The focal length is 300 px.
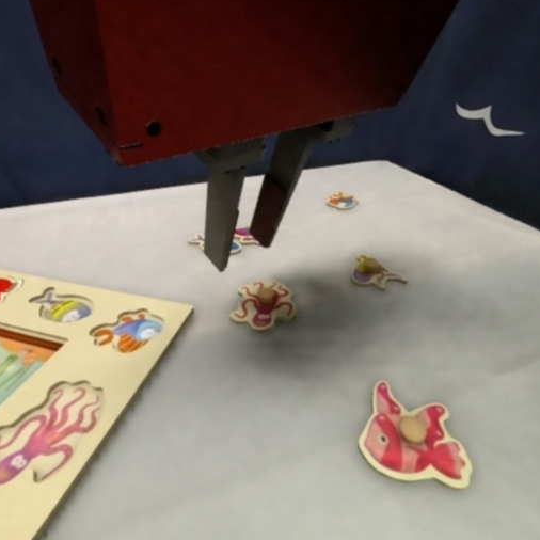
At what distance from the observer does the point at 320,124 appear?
15.4cm

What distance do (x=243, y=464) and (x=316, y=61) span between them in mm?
182

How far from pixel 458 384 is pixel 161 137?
208 millimetres

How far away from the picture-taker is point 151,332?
22.4 centimetres

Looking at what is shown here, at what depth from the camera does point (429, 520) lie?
126 mm

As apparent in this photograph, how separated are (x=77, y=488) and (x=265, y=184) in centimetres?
19.5

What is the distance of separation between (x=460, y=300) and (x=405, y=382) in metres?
0.105

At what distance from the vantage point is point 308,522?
0.128 m

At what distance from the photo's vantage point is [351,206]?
0.391 metres

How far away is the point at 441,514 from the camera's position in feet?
0.418

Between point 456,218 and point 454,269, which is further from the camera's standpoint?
point 456,218

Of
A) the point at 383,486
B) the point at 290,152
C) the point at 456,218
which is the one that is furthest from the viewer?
the point at 456,218

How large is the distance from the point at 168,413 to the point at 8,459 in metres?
0.081

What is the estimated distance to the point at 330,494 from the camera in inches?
5.37

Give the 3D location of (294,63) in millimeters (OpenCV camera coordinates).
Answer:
(8, -68, 101)

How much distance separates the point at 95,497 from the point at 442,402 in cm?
19.3

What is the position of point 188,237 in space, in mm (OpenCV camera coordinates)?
(-93, -37, 347)

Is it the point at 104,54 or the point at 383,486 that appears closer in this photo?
the point at 104,54

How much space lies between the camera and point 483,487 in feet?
0.442

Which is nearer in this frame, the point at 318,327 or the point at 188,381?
the point at 188,381

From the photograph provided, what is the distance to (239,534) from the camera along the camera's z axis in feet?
0.415

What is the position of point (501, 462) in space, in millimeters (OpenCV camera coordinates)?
(119, 99, 143)

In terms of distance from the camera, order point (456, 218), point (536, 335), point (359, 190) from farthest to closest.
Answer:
point (359, 190)
point (456, 218)
point (536, 335)
